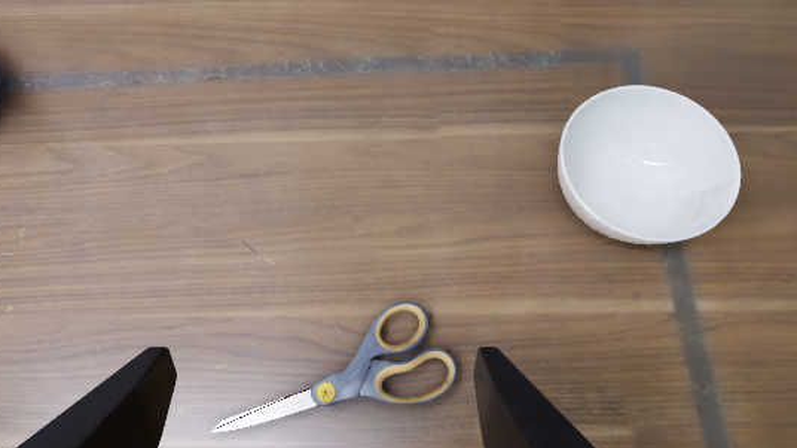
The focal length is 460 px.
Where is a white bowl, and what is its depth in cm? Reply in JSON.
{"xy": [680, 189], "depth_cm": 40.3}
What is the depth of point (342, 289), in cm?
41.0
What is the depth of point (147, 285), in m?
0.416
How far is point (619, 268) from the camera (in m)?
0.409
